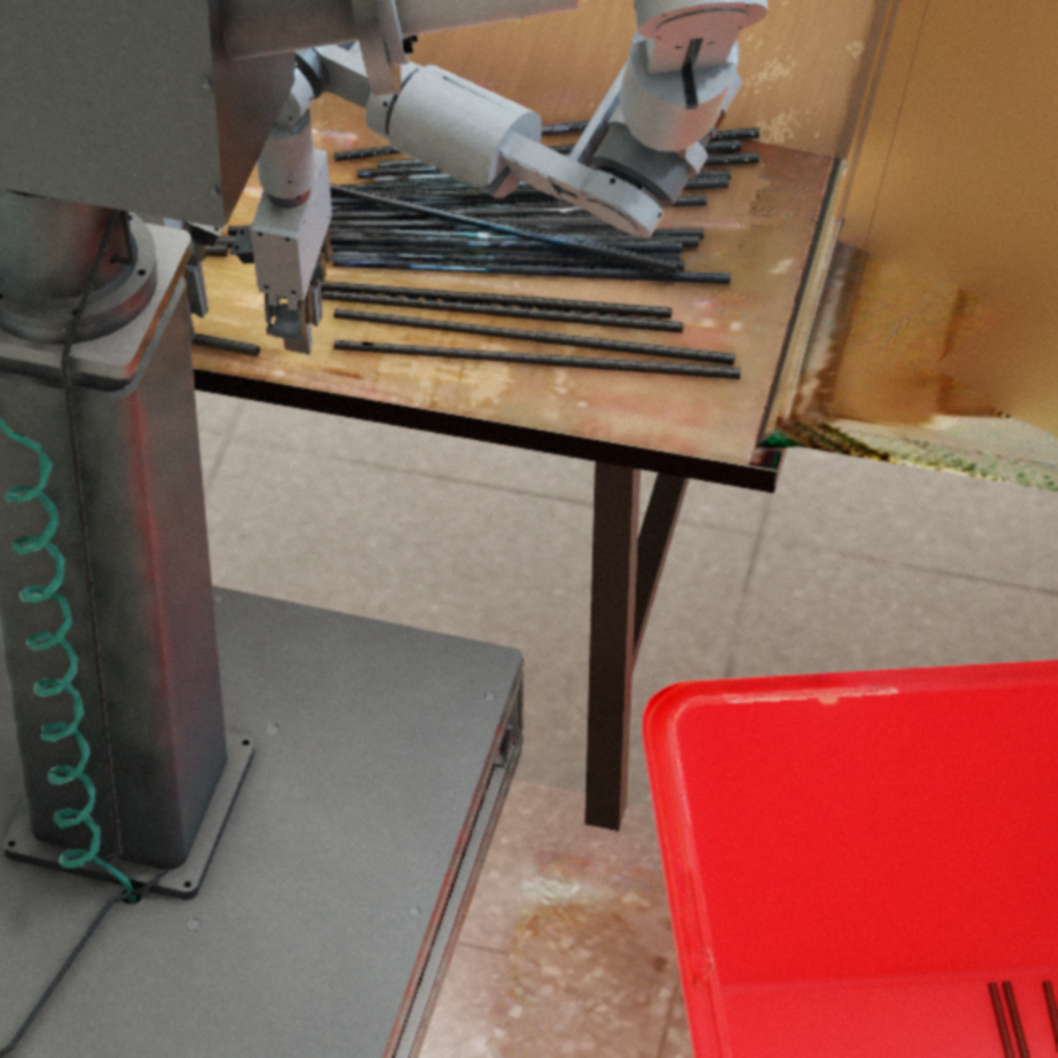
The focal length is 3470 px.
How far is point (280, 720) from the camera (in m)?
3.060
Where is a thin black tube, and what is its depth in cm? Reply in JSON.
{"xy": [678, 368], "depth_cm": 301.7}
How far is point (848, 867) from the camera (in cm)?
322.1
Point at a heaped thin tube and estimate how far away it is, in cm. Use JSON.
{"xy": [726, 276], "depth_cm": 309.1}
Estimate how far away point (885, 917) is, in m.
3.265
